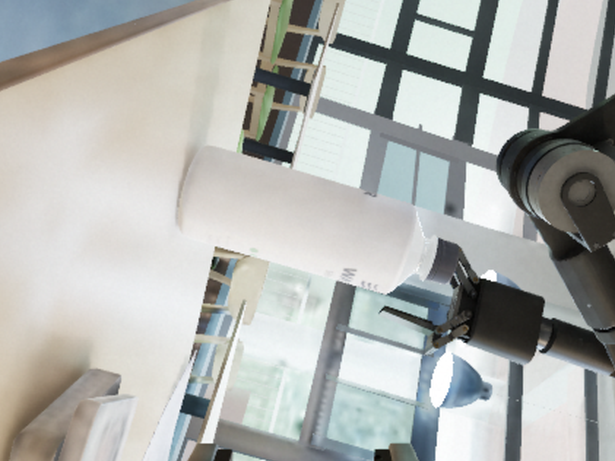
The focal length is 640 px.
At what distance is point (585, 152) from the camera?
555 millimetres

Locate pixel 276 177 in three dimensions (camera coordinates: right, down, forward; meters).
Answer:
(-0.020, -0.034, 0.432)

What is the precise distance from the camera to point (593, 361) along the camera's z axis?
30.69 inches

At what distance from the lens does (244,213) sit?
0.423 meters

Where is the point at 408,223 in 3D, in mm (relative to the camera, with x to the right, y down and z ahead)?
(68, -3, 430)

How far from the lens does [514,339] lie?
76.9cm

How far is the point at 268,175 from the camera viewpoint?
1.415 feet

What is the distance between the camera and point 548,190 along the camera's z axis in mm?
564

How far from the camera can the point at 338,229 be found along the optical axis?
424mm

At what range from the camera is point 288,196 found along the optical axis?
42.6cm
